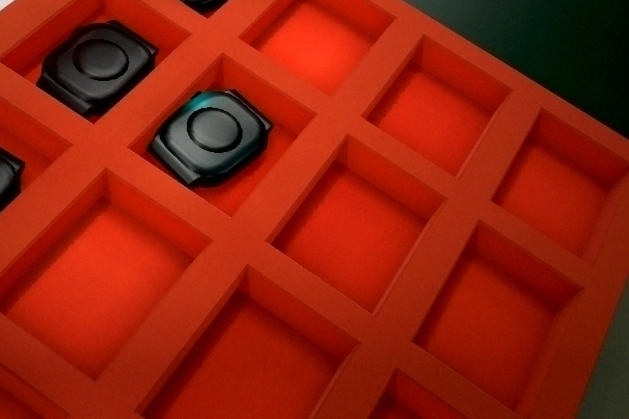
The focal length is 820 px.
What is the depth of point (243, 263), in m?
0.315
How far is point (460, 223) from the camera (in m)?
0.352
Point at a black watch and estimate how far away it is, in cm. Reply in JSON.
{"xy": [187, 138], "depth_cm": 35.1}
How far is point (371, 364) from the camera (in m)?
0.304
